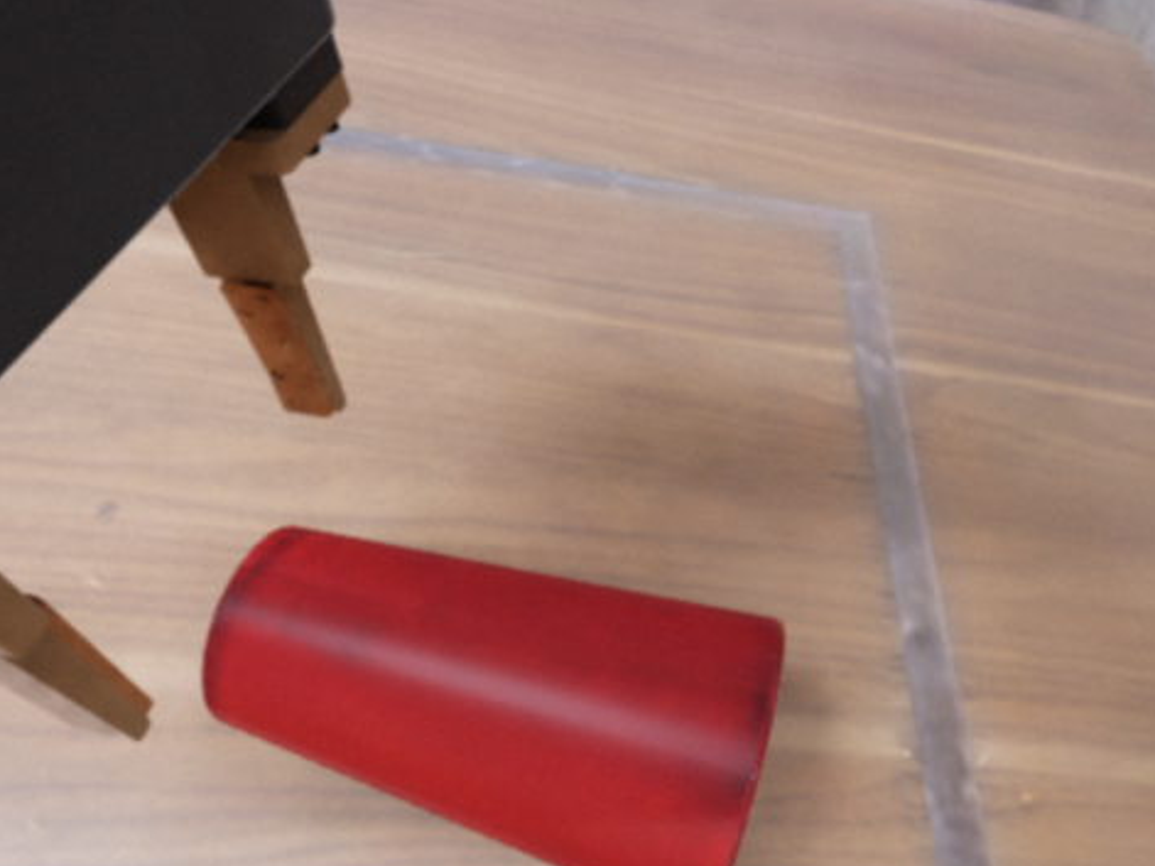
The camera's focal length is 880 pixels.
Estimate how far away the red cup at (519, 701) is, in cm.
20.9
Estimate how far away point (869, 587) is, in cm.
31.6
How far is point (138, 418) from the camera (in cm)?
30.1
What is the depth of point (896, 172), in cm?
45.4
